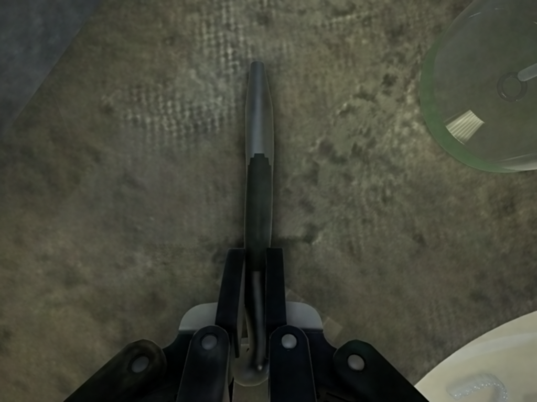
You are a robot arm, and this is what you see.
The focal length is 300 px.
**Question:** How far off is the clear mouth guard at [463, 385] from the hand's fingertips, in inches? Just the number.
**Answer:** 10.3

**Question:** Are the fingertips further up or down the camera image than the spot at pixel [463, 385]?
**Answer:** up

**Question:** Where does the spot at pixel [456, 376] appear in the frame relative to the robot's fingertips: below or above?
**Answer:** below

